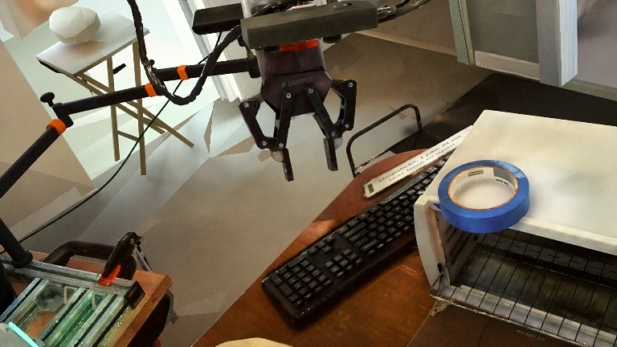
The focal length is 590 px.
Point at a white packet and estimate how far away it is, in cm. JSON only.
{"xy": [428, 159], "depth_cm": 117.0}
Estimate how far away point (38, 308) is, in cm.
114.8
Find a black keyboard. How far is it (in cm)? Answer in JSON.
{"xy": [382, 222], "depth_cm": 104.8}
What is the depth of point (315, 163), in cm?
265.0
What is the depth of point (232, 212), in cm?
254.2
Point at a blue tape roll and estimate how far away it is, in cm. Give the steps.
Position in the image: (449, 182)
Endpoints: (438, 196), (530, 196)
Size in pixels = 530 - 438 = 92 px
True size ≈ 10.8 cm
Distance = focal length × true size / size in pixels = 590 × 10.8 / 92 = 69.3 cm
